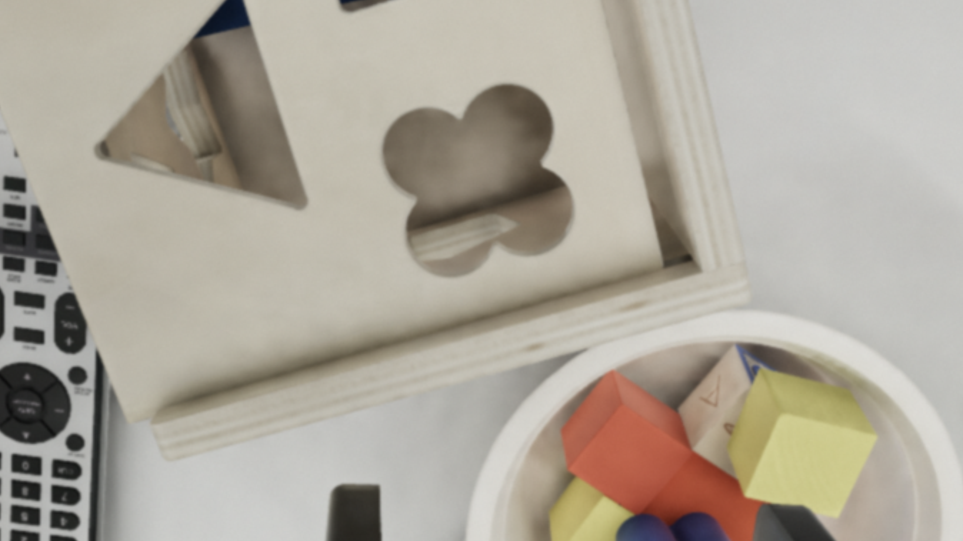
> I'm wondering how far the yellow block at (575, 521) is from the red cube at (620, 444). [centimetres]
My estimate is 3.3 cm.
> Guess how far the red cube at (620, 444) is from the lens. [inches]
The depth is 15.0 in.
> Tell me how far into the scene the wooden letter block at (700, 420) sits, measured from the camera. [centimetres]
The wooden letter block at (700, 420) sits about 39.0 cm away.
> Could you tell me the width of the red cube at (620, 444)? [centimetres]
Somewhere near 4.1 cm.
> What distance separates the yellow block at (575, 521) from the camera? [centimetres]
Close to 39.8 cm.
